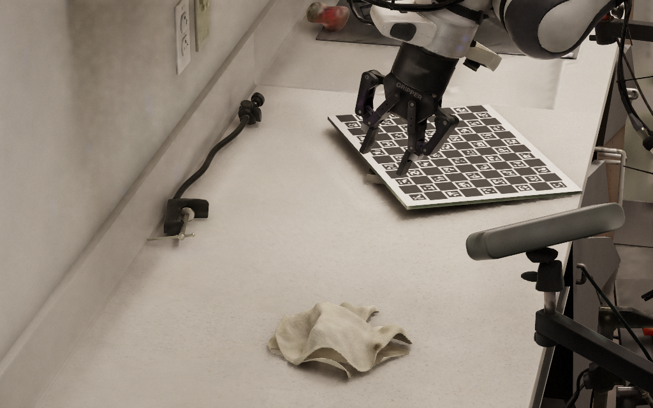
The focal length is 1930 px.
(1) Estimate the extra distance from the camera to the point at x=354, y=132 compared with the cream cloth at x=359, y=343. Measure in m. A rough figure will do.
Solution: 0.6 metres
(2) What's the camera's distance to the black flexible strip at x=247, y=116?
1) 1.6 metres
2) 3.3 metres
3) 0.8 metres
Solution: 2
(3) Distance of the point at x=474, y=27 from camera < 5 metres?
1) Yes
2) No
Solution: 1
